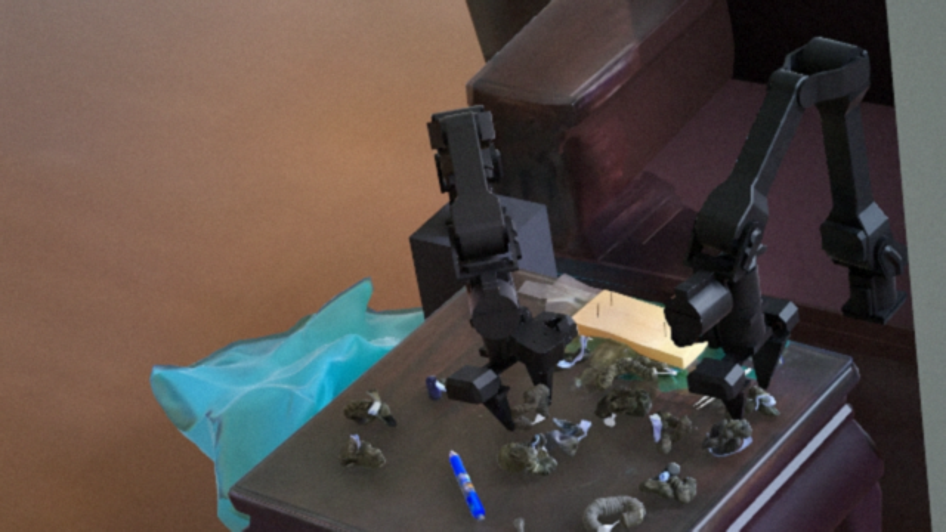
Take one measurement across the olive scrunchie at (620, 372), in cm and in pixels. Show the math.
True size ≈ 9.1 cm
Edge pixels: (596, 377), (666, 365)
Size in pixels = sqrt((666 - 596)^2 + (377 - 365)^2) = 71 px
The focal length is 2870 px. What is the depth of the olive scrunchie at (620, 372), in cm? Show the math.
Distance from the camera = focal length * true size / size in pixels = 2870 * 9.1 / 71 = 367.8 cm
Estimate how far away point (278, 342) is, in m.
4.661
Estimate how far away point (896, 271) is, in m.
3.607
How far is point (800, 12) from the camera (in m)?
4.492
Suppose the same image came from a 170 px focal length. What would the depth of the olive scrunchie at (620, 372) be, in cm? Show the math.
Distance from the camera = focal length * true size / size in pixels = 170 * 9.1 / 71 = 21.8 cm
